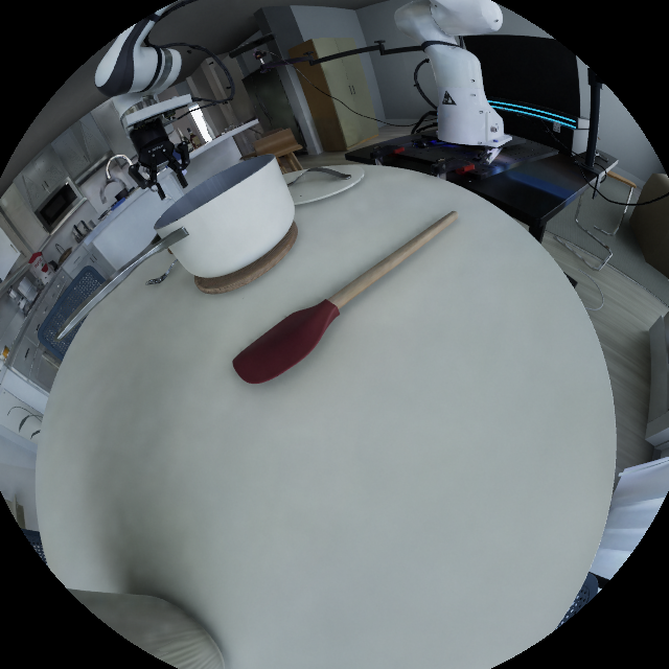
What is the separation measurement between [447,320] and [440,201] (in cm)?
23.0

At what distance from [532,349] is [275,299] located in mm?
264

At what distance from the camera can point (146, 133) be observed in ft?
0.925

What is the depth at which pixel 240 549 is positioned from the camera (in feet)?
0.442

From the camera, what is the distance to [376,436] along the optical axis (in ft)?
0.549

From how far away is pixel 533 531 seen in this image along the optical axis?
0.092m

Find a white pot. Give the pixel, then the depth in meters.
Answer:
(238, 227), 0.263 meters

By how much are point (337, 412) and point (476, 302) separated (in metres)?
0.157

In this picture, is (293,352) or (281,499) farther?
(293,352)

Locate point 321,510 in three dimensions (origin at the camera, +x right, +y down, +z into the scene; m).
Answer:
(-0.009, 0.120, 0.145)

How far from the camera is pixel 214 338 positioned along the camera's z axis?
0.901 feet

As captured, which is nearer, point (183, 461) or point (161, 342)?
point (183, 461)

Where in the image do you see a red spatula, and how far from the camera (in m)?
(291, 341), 0.221 m

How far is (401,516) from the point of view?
0.130m

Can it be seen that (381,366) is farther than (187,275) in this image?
No

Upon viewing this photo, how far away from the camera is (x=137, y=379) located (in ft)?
0.909

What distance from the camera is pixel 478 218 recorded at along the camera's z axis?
0.278m

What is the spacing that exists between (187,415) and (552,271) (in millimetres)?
416

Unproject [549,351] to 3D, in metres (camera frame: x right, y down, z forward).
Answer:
(0.179, 0.014, 0.159)
